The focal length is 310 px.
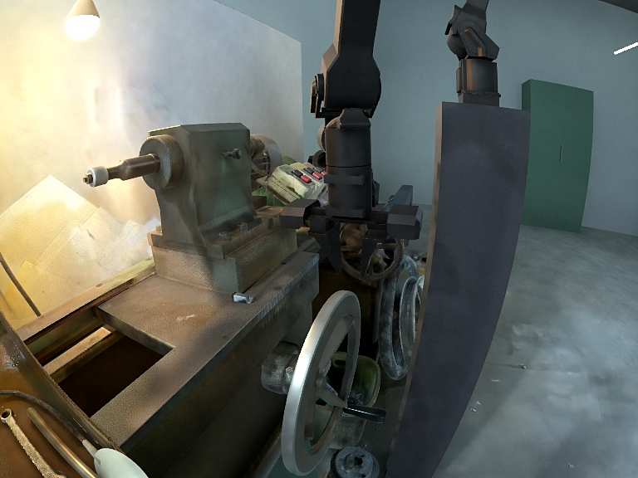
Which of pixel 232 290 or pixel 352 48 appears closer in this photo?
pixel 352 48

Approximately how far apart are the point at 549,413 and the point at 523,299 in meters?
0.99

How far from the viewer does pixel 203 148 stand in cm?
38.9

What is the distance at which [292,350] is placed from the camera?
435 millimetres

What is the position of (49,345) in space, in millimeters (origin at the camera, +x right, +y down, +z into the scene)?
(-411, 163, 322)

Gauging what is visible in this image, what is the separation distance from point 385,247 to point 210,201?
69.9 centimetres

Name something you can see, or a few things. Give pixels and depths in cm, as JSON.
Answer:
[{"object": "white spoon-shaped paddle", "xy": [107, 466], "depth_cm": 12.7}, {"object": "combination wrench", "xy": [60, 473], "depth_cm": 11.5}, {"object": "large silver handwheel", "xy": [306, 391], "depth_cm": 29.4}, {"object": "straight metal rod", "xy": [61, 445], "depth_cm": 13.4}]

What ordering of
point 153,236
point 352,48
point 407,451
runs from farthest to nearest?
point 407,451
point 153,236
point 352,48

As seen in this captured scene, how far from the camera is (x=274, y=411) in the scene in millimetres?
457

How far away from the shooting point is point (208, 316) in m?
0.38

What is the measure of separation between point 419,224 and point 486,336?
0.31 m

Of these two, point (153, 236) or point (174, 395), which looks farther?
point (153, 236)

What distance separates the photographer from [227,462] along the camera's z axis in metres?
0.33

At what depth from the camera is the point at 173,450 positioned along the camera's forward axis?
0.23 metres

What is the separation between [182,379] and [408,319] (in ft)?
3.07

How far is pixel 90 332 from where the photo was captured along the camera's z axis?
1.211 ft

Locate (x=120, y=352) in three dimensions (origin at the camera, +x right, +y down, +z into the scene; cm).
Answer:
(-32.7, 18.6, 41.0)

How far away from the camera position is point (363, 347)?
125.5 cm
